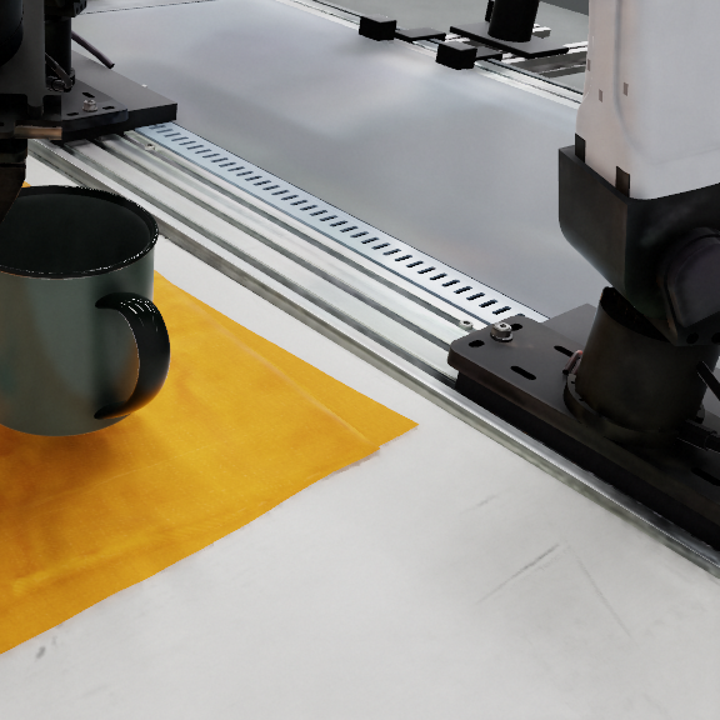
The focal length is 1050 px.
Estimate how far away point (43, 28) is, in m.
0.43
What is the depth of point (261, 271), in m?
0.73
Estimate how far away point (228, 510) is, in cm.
49.1
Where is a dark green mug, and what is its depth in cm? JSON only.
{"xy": [104, 360], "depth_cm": 46.6}
